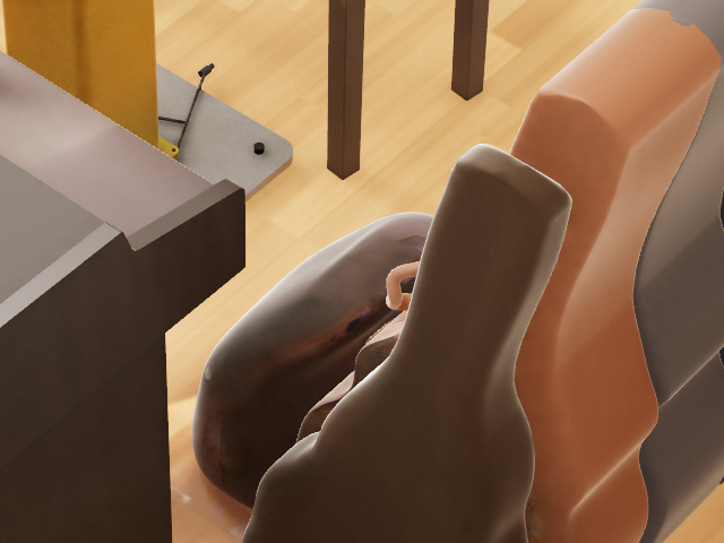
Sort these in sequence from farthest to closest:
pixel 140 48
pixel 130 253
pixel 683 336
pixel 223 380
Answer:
pixel 140 48 → pixel 223 380 → pixel 683 336 → pixel 130 253

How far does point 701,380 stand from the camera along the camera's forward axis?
165.05 inches

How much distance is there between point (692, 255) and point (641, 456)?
0.27m

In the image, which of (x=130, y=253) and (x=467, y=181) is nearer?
(x=467, y=181)

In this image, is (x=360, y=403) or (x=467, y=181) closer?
(x=467, y=181)

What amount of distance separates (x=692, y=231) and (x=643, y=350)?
0.15 m

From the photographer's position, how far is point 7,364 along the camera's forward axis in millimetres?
3692

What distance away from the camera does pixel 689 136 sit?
371.5 centimetres

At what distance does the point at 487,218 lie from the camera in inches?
138.81

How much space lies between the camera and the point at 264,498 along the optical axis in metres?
4.17

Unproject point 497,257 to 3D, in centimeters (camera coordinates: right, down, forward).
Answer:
(14.2, -1.5, 355.3)

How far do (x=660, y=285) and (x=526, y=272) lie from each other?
48.6 centimetres

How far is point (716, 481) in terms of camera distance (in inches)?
170.14

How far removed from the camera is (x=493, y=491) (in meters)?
3.87

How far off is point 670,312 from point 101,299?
2.283ft

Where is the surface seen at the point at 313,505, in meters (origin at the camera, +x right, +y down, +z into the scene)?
(-0.058, 0.282, 4.089)

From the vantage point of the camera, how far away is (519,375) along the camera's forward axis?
12.821 feet
